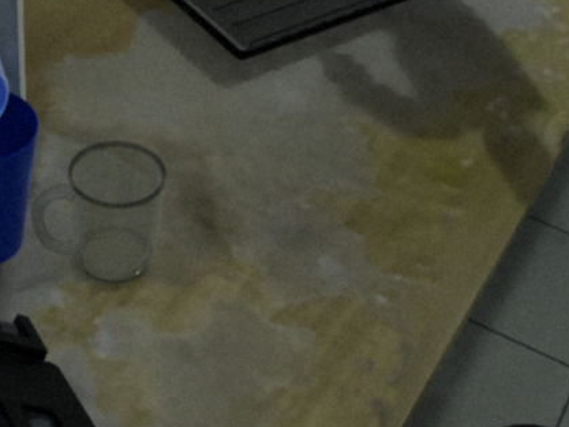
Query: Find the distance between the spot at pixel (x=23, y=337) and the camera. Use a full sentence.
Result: The spot at pixel (x=23, y=337) has a depth from the camera of 52 cm.
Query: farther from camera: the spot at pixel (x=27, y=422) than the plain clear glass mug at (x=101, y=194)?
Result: no
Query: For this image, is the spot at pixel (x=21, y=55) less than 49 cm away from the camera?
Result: no
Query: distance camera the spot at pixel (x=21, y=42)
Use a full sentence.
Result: The depth of the spot at pixel (x=21, y=42) is 84 cm.
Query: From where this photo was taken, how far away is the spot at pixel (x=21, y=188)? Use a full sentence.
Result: The distance from the camera to the spot at pixel (x=21, y=188) comes out to 82 cm.
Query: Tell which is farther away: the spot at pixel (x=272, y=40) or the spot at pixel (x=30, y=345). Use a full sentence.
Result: Comparing how far the spot at pixel (x=272, y=40) and the spot at pixel (x=30, y=345) are from the camera, the farther is the spot at pixel (x=272, y=40).
